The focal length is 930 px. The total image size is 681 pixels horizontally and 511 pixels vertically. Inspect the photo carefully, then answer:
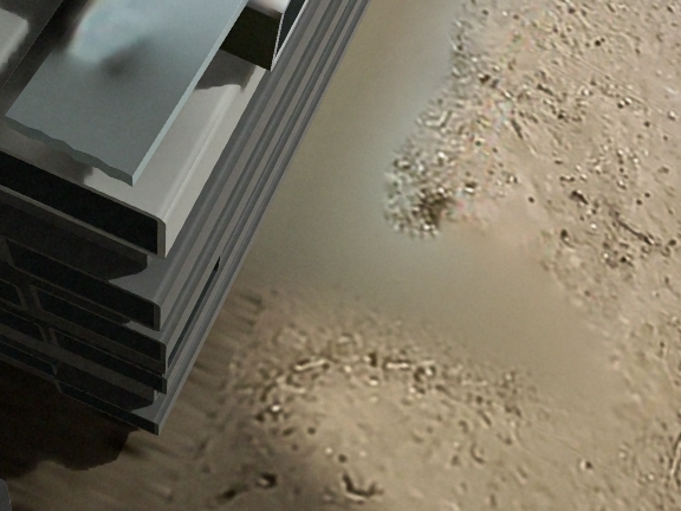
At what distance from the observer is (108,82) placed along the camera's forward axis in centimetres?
26.9

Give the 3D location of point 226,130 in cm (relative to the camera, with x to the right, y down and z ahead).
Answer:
(-4.2, -4.6, 34.1)

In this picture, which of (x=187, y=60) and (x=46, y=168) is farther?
(x=46, y=168)

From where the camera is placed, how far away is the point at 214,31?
28.2 cm

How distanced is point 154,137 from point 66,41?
4.0 centimetres

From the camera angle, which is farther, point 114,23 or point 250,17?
point 250,17

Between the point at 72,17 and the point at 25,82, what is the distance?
3.1 centimetres

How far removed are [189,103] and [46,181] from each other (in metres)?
0.06

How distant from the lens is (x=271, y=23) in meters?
0.30

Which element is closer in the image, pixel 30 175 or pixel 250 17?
pixel 250 17

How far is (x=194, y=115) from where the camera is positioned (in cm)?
32.0

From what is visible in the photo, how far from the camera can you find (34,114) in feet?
0.85

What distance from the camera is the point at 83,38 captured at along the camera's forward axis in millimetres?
273

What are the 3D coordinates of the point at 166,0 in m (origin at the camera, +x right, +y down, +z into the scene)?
(-0.053, -0.078, 0.283)

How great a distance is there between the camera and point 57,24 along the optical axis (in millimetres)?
324

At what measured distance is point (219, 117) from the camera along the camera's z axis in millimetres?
323

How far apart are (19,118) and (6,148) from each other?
4.7 centimetres
